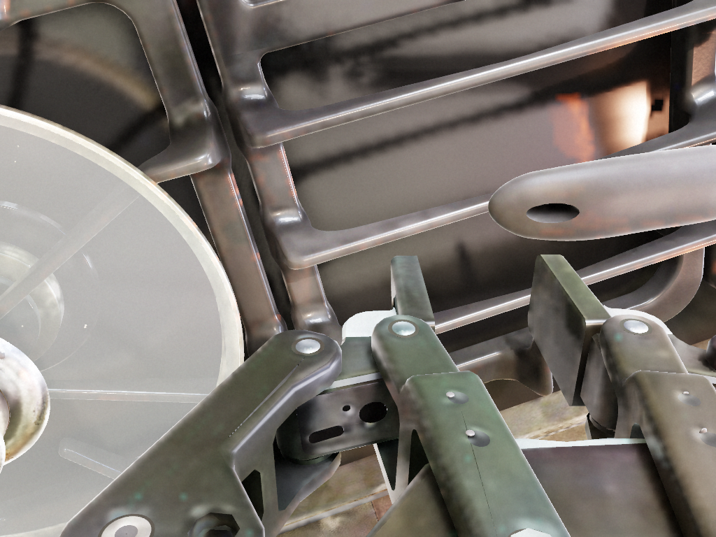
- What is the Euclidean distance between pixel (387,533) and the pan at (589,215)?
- 0.144 meters
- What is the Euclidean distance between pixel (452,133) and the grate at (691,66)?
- 0.106 meters
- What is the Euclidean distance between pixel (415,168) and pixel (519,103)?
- 0.056 meters
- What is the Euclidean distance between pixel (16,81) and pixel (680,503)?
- 0.258 meters
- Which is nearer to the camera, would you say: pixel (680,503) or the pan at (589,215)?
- Pixel (680,503)
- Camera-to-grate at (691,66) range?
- 0.287 meters
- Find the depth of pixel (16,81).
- 0.250 meters
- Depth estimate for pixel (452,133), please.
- 0.303 meters
